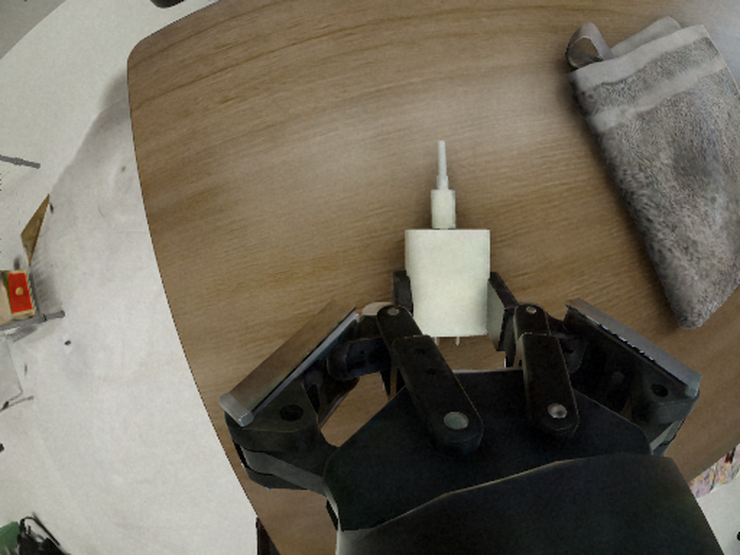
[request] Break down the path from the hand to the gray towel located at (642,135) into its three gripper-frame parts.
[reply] 0.121 m to the right, 0.084 m up and 0.030 m forward to get there.
